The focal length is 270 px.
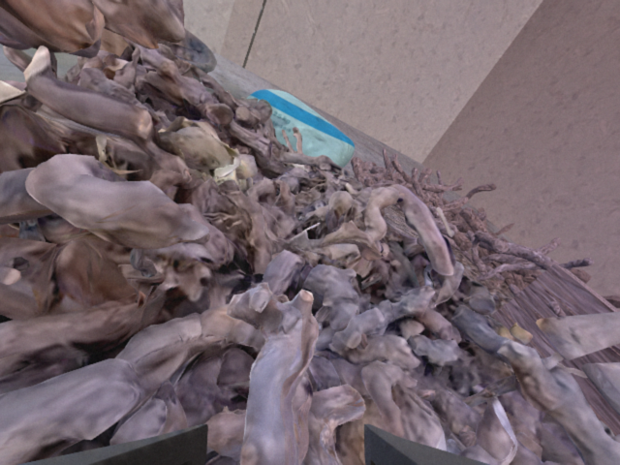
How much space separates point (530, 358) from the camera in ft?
1.139

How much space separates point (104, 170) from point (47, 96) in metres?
0.097

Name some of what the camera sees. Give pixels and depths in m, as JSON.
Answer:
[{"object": "arched root", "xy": [439, 257], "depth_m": 0.457}]

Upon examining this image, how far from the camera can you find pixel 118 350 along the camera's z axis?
0.281 metres

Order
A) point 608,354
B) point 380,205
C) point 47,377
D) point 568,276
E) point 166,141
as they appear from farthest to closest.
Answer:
point 568,276
point 608,354
point 380,205
point 166,141
point 47,377

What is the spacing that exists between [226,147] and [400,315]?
41.1 cm

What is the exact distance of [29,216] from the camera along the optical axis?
7.58 inches

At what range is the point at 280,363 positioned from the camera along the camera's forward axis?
0.157 meters

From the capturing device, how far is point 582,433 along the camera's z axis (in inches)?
13.10

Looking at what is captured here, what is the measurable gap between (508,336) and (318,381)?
33.16 inches

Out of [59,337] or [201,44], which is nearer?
[59,337]

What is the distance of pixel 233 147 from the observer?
0.764 m

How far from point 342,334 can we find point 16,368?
0.910ft

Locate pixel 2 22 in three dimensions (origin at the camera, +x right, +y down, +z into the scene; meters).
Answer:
(-0.236, -0.162, 0.216)

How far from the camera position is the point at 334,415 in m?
0.256

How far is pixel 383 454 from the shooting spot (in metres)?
0.086

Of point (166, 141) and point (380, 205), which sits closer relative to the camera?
point (166, 141)

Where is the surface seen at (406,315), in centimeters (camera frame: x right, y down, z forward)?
(17.2, 14.7, 46.6)
